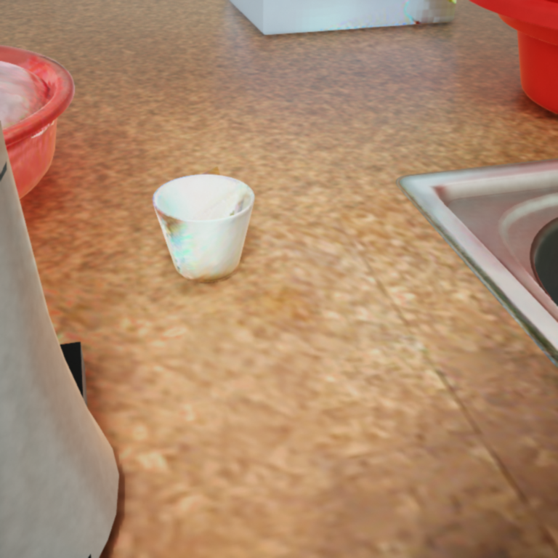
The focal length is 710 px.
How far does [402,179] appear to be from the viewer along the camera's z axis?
0.540 m

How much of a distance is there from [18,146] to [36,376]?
0.279 m

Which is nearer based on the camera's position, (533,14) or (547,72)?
(533,14)

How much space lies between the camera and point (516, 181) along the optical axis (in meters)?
0.550

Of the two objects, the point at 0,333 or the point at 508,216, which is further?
the point at 508,216

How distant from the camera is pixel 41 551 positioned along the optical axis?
9.03 inches

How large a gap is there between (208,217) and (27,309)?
0.236m

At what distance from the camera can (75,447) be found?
0.247 metres

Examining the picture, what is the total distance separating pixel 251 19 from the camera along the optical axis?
906 millimetres

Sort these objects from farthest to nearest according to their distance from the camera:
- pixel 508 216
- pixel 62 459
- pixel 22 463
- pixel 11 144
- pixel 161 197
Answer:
pixel 508 216, pixel 11 144, pixel 161 197, pixel 62 459, pixel 22 463

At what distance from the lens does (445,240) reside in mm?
467

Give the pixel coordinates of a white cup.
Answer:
(205, 241)

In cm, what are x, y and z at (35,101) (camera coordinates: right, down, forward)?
(-17.2, -12.5, 49.7)

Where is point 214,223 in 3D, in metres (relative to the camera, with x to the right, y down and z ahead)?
(-0.035, -0.030, 0.386)

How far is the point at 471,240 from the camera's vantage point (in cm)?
46.6

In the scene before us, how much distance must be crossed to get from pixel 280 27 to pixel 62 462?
73.0 centimetres

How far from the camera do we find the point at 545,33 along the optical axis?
58.9cm

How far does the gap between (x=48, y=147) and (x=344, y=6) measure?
50.8cm
